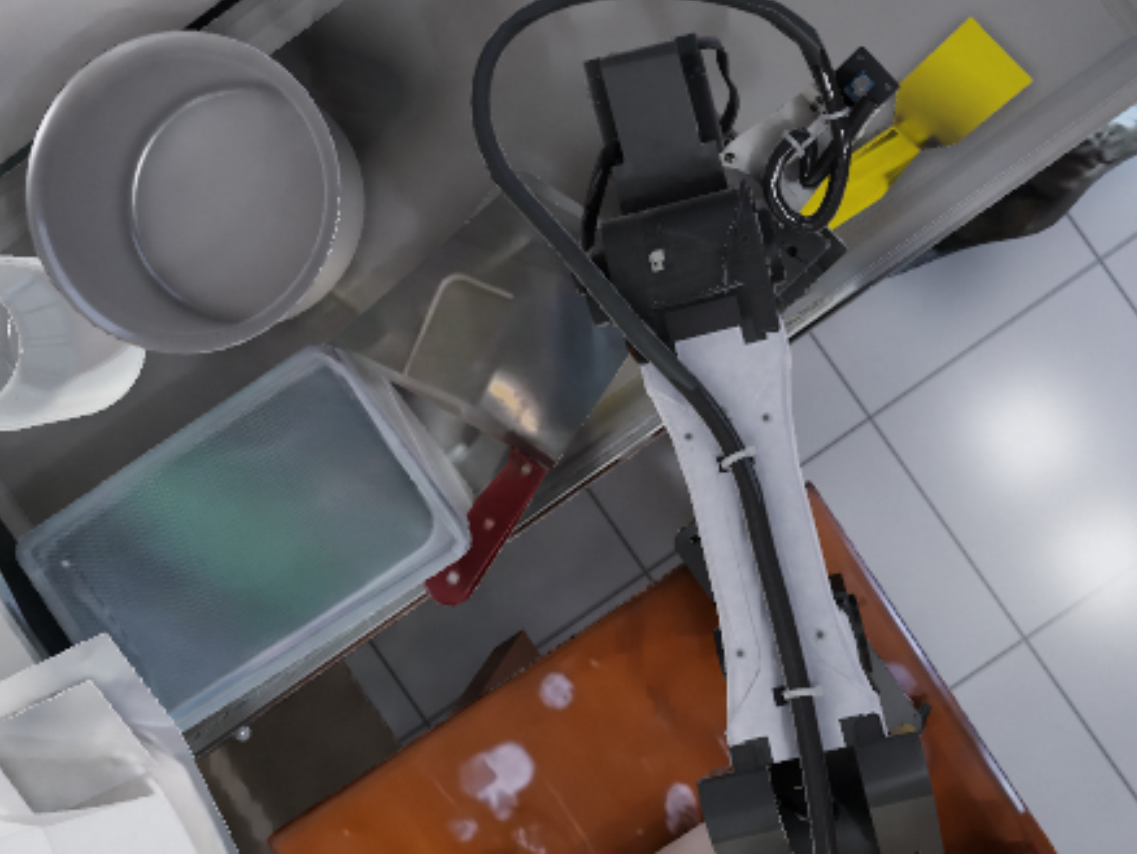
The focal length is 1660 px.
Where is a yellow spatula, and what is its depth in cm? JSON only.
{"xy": [951, 86], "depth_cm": 106.1}
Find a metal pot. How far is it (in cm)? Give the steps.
Position in the image: (229, 162)
Edges: (70, 79), (302, 311)
Size in the image = sqrt((302 - 70)^2 + (311 - 79)^2) = 328 px
Actual size ≈ 19.6 cm
Distance = focal length * actual size / size in the image = 1660 * 19.6 / 328 = 99.2 cm
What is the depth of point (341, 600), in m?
0.998
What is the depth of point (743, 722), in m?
0.664
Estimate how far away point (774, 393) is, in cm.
69.1
